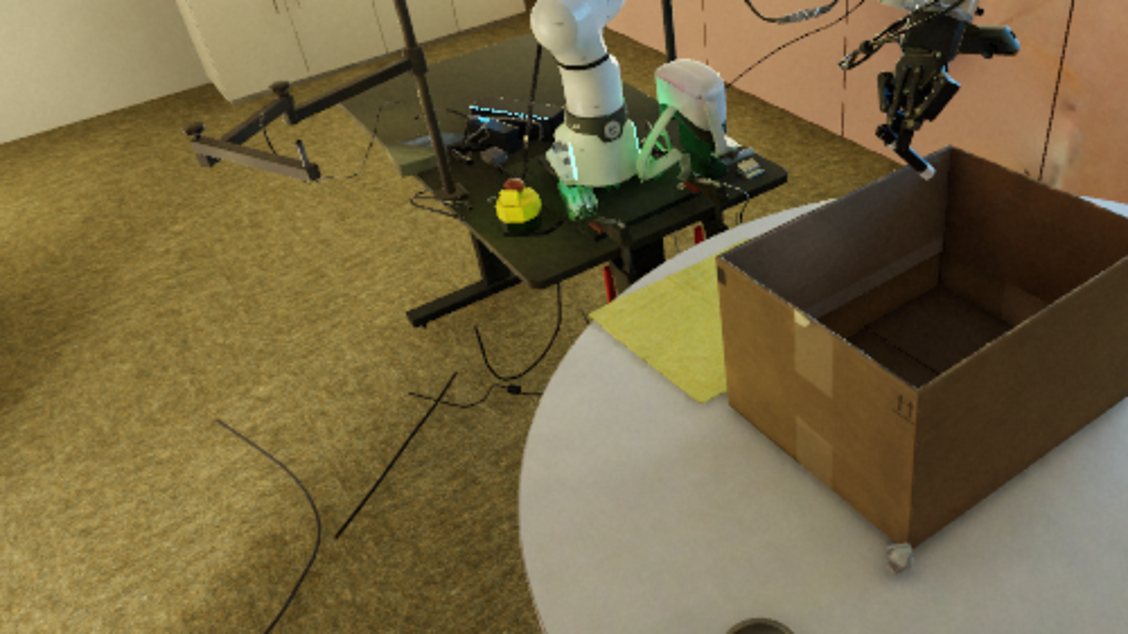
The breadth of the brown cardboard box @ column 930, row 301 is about 0.5 metres.
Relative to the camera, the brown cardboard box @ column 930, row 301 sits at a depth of 1.5 metres.
